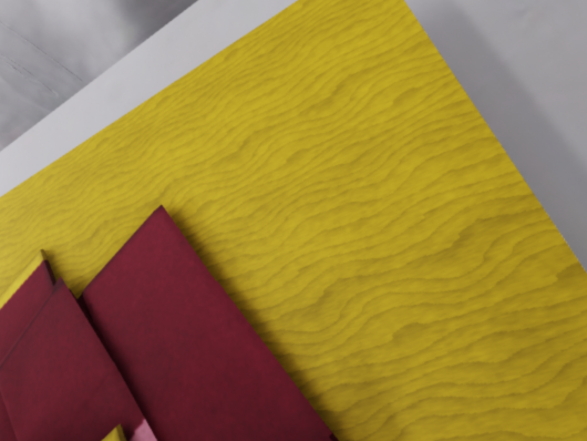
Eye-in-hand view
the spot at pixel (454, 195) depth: 19cm
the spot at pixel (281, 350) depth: 19cm
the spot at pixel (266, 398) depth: 18cm
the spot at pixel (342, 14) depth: 25cm
